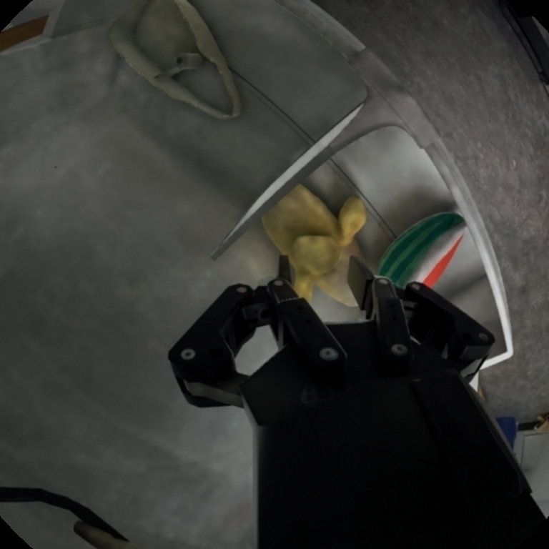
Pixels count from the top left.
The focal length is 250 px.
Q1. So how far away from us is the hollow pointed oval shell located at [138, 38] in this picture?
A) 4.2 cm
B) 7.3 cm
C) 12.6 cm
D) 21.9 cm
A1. C

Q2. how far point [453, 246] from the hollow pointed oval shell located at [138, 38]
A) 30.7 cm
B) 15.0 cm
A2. A

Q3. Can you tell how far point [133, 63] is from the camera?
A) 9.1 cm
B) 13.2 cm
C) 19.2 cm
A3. B

